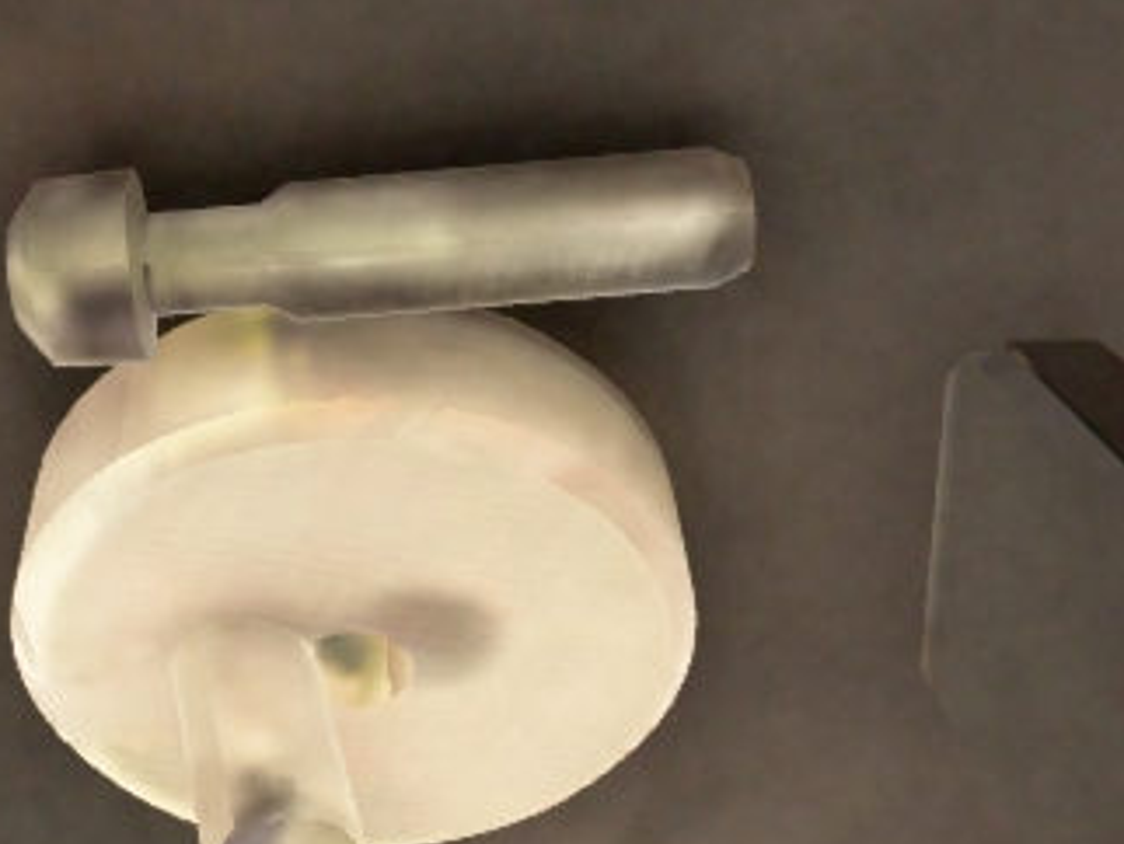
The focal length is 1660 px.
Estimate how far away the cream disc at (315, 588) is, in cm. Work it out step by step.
True span ≈ 4.0 cm
Edge pixels: (39, 711), (652, 439)
Span in pixels = √((652 − 39)² + (711 − 439)²) = 671 px
Depth = focal length × true span ÷ span in pixels = 1660 × 4.0 ÷ 671 = 9.9 cm
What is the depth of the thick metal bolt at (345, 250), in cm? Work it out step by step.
True span ≈ 3.8 cm
Edge pixels: (7, 273), (753, 224)
Span in pixels = √((753 − 7)² + (273 − 224)²) = 748 px
Depth = focal length × true span ÷ span in pixels = 1660 × 3.8 ÷ 748 = 8.4 cm
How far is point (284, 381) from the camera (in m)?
0.09
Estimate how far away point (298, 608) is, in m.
0.10
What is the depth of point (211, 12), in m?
0.08
